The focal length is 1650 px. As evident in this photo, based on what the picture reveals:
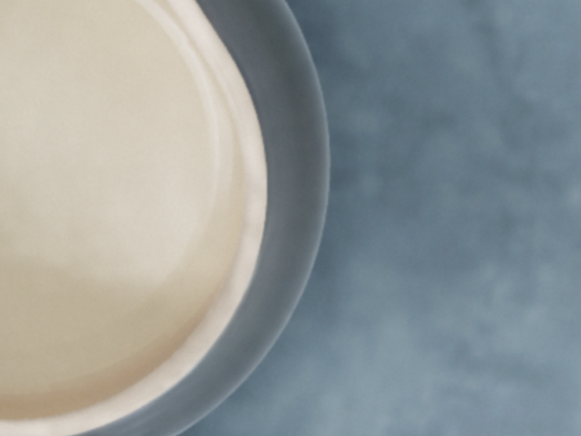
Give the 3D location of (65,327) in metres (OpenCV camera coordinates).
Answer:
(-0.036, 0.017, 0.262)

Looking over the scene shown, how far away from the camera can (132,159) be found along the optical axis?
0.857ft

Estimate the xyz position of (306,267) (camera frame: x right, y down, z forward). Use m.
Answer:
(0.002, 0.007, 0.229)

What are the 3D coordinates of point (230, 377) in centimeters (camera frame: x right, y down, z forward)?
(-0.8, 2.1, 22.3)

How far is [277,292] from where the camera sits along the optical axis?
218mm

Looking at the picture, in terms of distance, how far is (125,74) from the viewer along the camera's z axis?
26.0cm

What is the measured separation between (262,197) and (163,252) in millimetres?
68

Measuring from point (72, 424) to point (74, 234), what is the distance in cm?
6.9

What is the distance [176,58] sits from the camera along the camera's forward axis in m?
0.26

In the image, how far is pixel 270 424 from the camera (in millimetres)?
273

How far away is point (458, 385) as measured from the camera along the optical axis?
0.908 feet

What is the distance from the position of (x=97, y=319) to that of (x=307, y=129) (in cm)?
6.0

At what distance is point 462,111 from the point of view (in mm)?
273

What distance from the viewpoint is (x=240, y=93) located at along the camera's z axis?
0.643ft

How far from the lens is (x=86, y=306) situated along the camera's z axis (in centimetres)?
26.2
